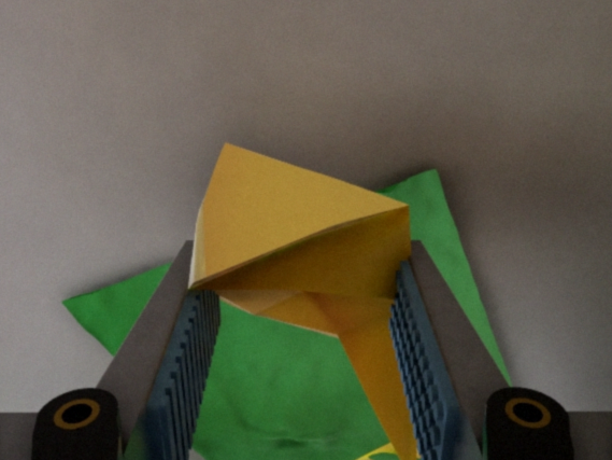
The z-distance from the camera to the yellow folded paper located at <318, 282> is 13.1 centimetres.
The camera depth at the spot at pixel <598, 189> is 20.0 centimetres.
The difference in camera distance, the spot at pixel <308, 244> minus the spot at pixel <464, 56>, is -4.2 centimetres.
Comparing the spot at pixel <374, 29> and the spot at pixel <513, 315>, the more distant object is the spot at pixel <513, 315>.
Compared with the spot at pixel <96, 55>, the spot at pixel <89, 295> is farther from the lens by 5.0 centimetres.
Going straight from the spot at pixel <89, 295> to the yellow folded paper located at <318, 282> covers 12.2 centimetres.
